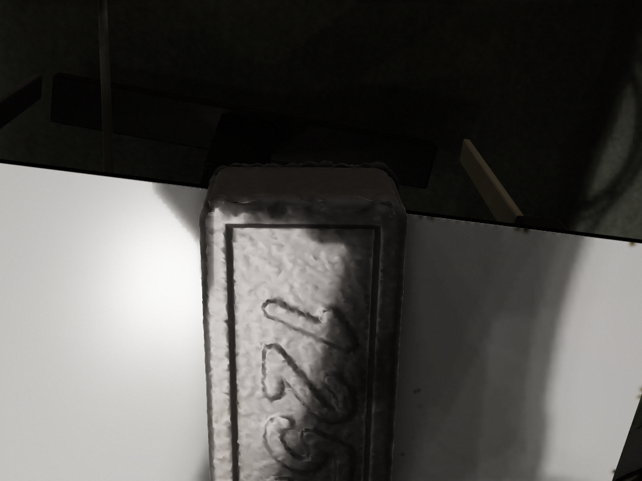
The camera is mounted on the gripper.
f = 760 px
The point at [124, 37] sits 1.16 m from the camera.
The grey block at [290, 377] sits 0.20 m from the camera.
As the crow flies, the grey block at [290, 377] to the point at [302, 50] is 1.04 m.
Between the point at [302, 50] and the point at [348, 335], the one closer to the camera is the point at [348, 335].
